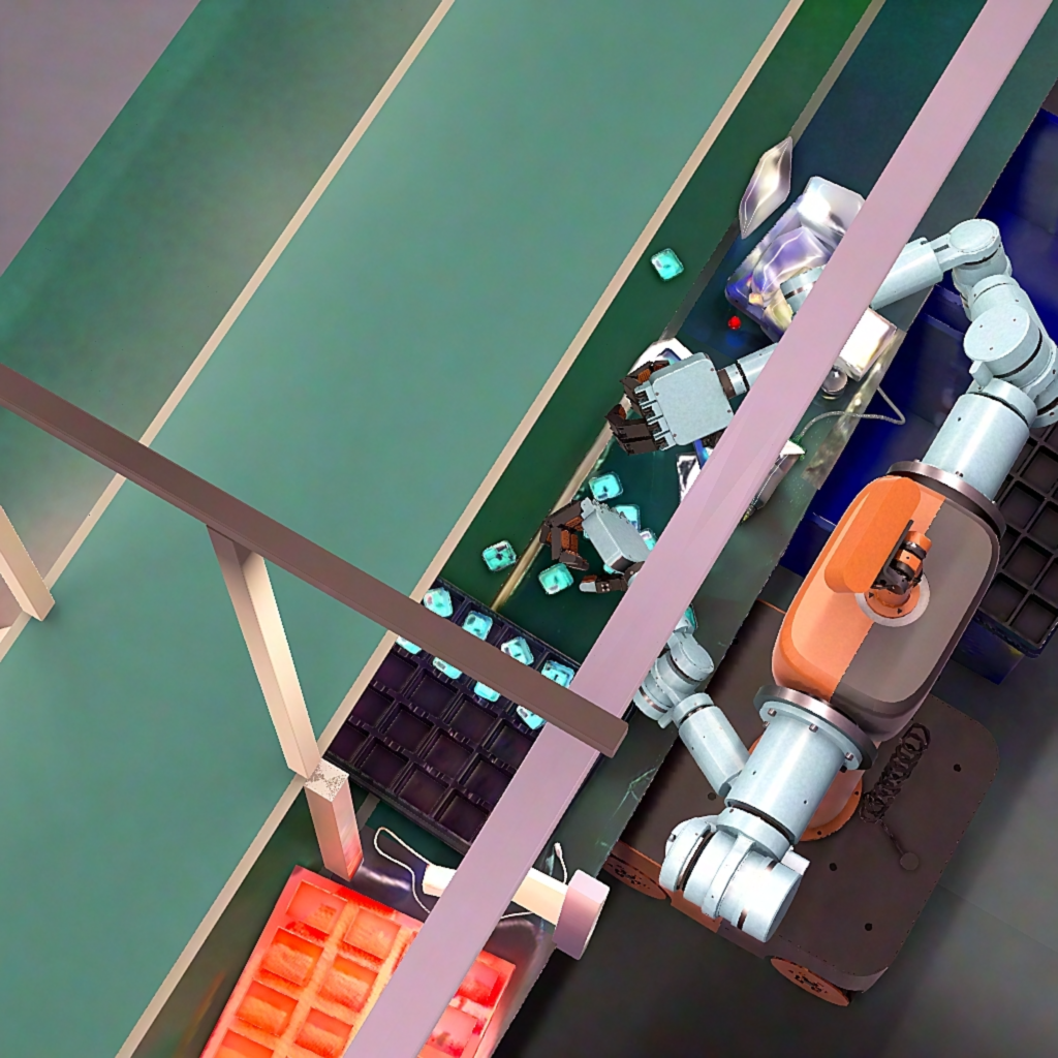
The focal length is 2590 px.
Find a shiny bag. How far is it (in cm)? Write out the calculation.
Pixel: (766, 200)
Edges: (750, 180), (787, 197)
Size in the image = √((787 − 750)² + (197 − 180)²) = 41 px
Real size ≈ 6.1 cm
Depth = focal length × real size / size in the image = 2590 × 6.1 / 41 = 385.3 cm
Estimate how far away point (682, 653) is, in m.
3.483
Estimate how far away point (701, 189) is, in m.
3.933
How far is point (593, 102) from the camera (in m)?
3.467
